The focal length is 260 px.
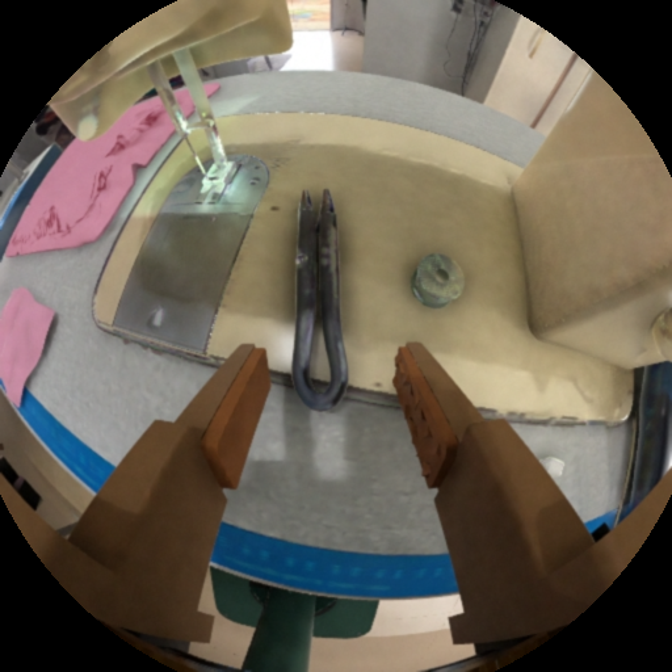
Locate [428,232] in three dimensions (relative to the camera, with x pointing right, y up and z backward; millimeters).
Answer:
(44, 49, -109)

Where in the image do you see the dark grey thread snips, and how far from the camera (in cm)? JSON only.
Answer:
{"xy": [303, 282], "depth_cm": 9.3}

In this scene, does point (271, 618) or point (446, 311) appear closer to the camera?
point (446, 311)

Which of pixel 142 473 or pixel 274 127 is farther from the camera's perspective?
pixel 274 127

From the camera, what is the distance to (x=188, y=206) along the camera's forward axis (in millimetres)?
113

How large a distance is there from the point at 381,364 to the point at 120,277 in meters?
0.145

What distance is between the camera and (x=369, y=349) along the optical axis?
0.320 feet

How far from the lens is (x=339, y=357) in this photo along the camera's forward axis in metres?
0.088

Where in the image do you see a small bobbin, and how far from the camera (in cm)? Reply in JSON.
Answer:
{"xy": [437, 271], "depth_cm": 9.5}

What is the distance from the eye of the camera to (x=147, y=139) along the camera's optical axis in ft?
0.425

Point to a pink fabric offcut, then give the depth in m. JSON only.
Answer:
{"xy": [47, 318], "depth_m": 0.100}

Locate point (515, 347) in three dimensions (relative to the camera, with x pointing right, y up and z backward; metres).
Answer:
(0.083, -0.005, -0.098)

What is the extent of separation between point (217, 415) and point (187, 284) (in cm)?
8.8

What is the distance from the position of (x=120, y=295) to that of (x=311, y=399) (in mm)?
117

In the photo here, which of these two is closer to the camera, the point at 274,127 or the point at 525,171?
the point at 525,171

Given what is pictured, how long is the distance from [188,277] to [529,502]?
5.18 inches

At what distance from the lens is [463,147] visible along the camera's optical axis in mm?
127

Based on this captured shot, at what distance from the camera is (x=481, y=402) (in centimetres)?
9.3

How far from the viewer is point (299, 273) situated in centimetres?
9.4

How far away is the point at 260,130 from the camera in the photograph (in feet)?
0.419
